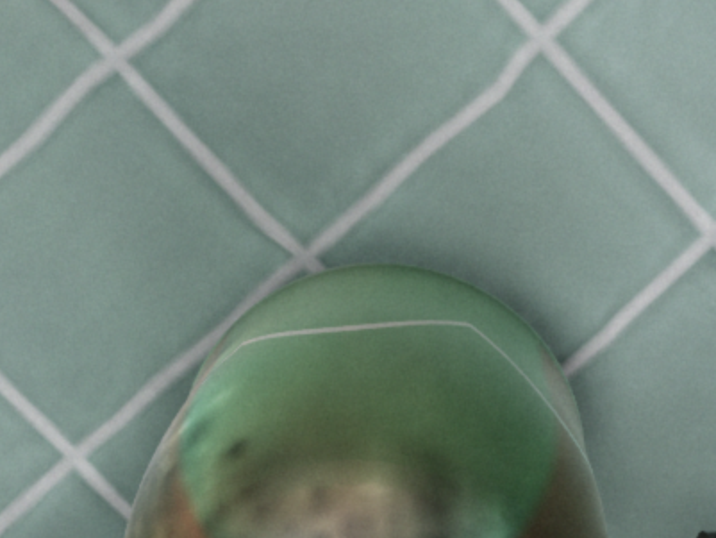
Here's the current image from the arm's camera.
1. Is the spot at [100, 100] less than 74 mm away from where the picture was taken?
no
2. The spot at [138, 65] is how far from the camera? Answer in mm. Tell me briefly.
Close to 141 mm.
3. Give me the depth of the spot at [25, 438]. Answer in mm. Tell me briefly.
Maybe 152 mm.
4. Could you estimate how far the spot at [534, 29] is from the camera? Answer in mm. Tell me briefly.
The depth is 136 mm.
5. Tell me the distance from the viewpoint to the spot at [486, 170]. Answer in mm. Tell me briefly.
The camera is 140 mm from the spot at [486, 170].
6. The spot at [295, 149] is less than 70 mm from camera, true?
no
